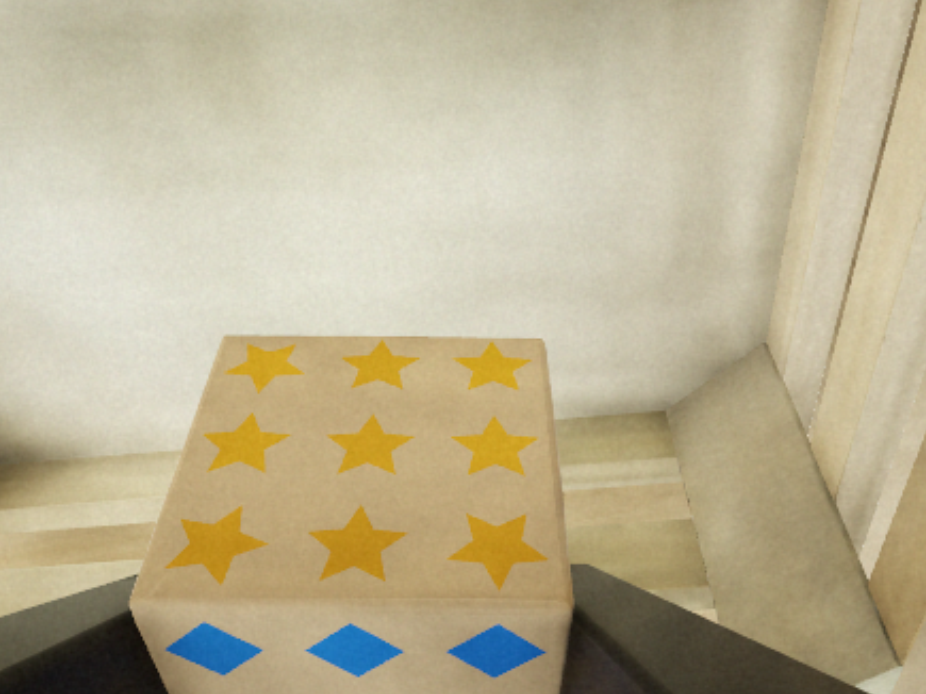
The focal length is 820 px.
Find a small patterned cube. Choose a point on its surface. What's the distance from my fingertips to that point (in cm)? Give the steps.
Where the fingertips would meet: pixel (396, 598), depth ≈ 7.6 cm
Small patterned cube: pixel (328, 609), depth ≈ 5.3 cm
Ahead = object depth - fingertip depth = 5.3 - 7.6 = -2.3 cm
Right of the fingertips ≈ -0.3 cm
Down from the fingertips ≈ -0.4 cm
Straight-line distance = sqrt(ahead^2 + right^2 + down^2) = sqrt((-2.3)^2 + (-0.3)^2 + (-0.4)^2) = 2.4 cm
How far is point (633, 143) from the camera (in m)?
0.10
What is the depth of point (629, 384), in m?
0.13
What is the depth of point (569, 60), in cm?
9.8
